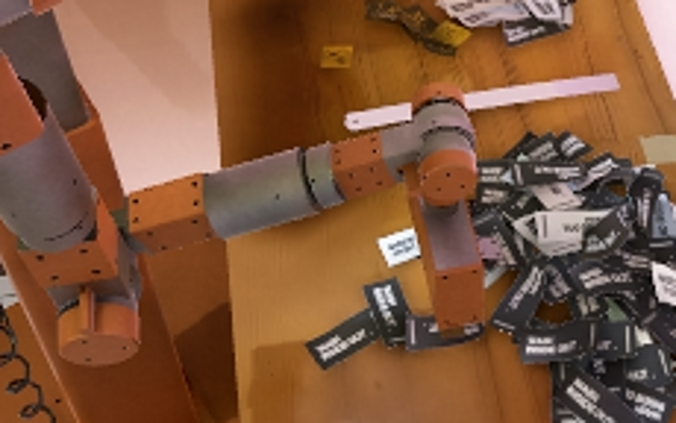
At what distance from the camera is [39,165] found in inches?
34.69

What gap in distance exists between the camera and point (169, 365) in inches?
65.32

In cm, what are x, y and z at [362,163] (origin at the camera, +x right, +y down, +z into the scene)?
(2.0, -3.9, 103.0)

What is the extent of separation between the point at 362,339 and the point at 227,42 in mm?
482

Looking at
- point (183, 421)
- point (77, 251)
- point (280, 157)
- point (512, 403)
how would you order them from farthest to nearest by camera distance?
point (183, 421) → point (512, 403) → point (280, 157) → point (77, 251)

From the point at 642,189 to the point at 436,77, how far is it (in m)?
0.30

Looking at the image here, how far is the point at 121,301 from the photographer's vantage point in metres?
1.06

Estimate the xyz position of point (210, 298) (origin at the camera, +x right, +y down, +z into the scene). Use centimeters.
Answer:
(-18.9, 12.9, 195.3)

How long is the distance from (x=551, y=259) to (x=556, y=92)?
0.27 metres

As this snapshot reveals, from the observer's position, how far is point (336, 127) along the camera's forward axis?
4.972 feet

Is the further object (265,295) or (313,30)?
(313,30)

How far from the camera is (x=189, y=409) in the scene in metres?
1.76

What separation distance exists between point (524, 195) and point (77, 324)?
565 mm

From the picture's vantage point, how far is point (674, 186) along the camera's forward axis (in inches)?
55.90

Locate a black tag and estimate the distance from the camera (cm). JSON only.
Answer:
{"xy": [351, 342], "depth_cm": 132.5}

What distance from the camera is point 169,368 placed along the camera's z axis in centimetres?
166.4

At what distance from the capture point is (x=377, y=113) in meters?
1.52

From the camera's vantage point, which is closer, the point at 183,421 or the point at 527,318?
the point at 527,318
